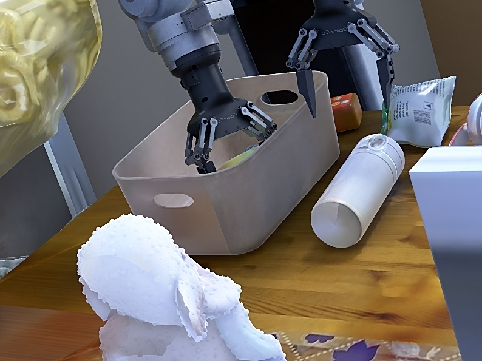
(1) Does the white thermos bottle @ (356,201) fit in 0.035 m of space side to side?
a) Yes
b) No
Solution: b) No
